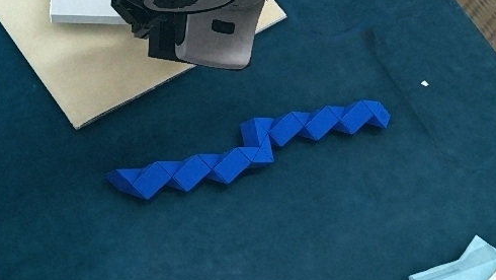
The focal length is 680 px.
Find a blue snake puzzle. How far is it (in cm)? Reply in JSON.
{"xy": [144, 181], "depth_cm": 67.9}
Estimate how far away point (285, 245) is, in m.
0.704
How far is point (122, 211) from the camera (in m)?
0.688
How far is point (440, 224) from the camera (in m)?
0.750
